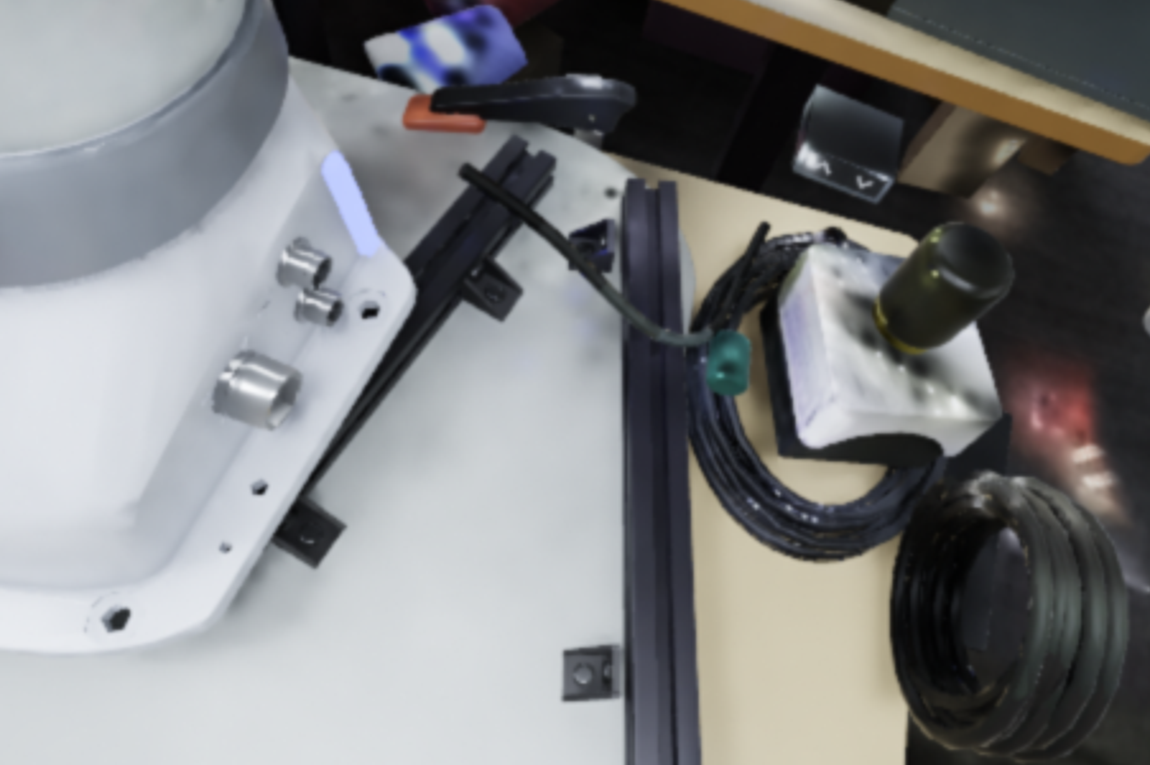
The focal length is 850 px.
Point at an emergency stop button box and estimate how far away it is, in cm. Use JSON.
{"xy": [909, 342], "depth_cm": 32.6}
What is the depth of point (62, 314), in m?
0.229
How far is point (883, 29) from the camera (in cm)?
46.1
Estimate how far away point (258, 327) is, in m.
0.282
